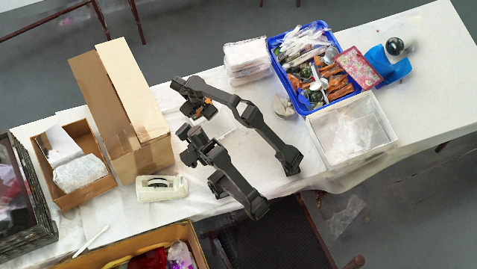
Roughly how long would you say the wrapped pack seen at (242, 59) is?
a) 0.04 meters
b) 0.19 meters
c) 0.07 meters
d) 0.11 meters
b
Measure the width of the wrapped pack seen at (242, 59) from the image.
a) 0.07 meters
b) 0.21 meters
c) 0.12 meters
c
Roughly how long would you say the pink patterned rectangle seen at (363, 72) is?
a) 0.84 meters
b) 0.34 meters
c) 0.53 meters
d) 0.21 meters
d
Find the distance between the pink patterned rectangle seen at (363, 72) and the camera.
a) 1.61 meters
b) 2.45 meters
b
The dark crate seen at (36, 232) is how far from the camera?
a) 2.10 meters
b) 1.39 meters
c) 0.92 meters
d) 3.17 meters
a
